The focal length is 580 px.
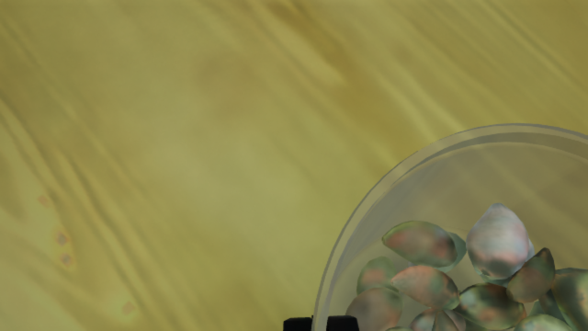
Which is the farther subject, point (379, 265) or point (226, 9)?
point (226, 9)

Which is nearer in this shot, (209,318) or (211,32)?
(209,318)

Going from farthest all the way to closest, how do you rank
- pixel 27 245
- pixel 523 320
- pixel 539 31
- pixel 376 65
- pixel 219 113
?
pixel 539 31
pixel 376 65
pixel 219 113
pixel 27 245
pixel 523 320

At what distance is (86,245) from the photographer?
10.08 inches

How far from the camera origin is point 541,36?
12.99 inches

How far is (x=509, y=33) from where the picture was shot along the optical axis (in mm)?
327

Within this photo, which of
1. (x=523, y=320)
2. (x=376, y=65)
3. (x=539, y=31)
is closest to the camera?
(x=523, y=320)

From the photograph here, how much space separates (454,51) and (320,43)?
0.075 m

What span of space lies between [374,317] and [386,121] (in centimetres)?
12.7

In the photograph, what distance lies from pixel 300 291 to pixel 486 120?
0.135 m

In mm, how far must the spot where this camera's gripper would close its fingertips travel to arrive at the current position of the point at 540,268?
82

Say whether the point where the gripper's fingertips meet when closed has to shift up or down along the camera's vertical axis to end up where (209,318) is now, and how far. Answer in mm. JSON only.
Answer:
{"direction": "down", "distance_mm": 20}

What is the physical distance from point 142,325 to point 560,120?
0.240 meters

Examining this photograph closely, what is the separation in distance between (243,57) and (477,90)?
0.127 metres

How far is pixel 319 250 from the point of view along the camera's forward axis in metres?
0.272

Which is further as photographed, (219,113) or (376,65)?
(376,65)

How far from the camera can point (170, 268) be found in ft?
0.850

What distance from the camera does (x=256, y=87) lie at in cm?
29.2

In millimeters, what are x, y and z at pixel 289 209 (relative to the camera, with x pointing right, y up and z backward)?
(-2, -21, -276)

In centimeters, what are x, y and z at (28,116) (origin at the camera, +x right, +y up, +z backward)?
(-12.4, 2.3, -26.9)

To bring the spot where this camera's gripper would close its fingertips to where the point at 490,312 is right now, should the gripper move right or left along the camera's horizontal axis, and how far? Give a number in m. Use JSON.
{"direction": "right", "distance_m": 0.063}

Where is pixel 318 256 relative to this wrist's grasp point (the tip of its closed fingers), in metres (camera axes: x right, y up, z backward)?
(0.004, 0.005, -0.097)

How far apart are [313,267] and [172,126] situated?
95 mm

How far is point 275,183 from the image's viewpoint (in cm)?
27.9

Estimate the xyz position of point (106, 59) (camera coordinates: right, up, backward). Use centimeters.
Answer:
(-9.2, 5.2, -28.3)

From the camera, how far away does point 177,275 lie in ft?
0.848

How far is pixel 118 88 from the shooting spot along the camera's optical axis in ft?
0.918
